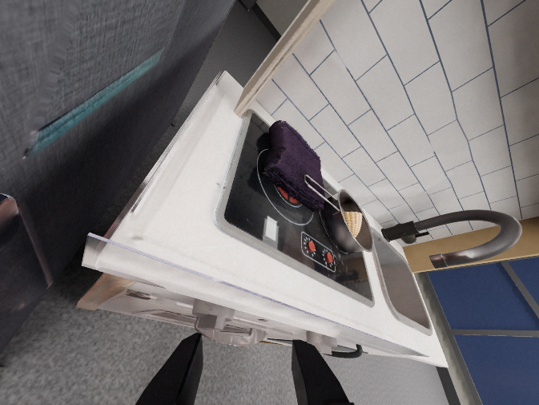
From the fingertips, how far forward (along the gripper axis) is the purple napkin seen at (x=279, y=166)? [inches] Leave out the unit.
4.1
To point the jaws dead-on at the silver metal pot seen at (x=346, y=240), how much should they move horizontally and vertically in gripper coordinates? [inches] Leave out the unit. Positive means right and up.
5.0, 1.0
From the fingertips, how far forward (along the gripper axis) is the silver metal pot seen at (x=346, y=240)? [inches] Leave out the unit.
5.7
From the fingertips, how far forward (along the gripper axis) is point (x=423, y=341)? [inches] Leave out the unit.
8.8
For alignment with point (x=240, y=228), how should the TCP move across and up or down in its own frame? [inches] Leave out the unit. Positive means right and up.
-0.3, 2.4
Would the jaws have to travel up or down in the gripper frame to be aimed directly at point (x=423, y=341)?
down
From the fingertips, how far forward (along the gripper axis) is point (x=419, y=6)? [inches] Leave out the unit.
5.0
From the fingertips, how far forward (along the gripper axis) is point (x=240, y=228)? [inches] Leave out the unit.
2.3
